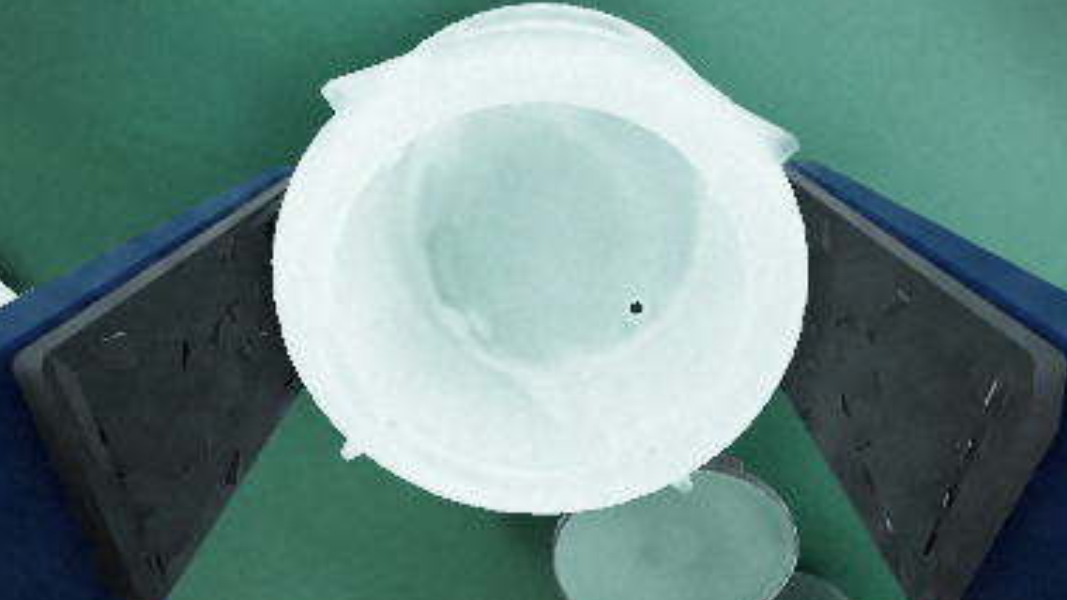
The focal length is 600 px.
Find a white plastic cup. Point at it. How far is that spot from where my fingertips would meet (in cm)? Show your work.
Where the fingertips would meet: at (540, 254), depth: about 8.8 cm
White plastic cup: at (598, 266), depth: about 10.2 cm
Ahead = object depth - fingertip depth = 10.2 - 8.8 = 1.4 cm
Right of the fingertips: about 1.0 cm
Down from the fingertips: about 0.0 cm
Distance = sqrt(ahead^2 + right^2 + down^2) = sqrt(1.4^2 + 1.0^2 + 0.0^2) = 1.7 cm
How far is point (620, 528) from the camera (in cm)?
12.6
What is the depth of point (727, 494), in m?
0.118
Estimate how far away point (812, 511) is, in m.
0.146
